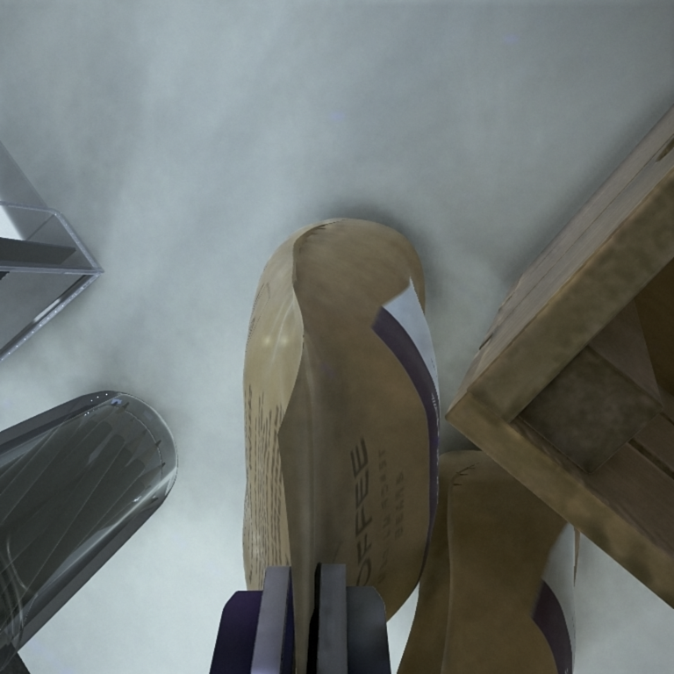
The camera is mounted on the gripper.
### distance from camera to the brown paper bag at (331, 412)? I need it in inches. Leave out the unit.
6.0

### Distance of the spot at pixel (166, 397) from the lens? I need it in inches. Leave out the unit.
13.6

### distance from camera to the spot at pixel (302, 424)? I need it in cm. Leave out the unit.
10.5

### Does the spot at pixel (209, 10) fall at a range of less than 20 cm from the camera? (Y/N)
N

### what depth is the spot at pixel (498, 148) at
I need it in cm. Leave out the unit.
26.8

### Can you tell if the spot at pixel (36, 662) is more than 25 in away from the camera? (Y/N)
N

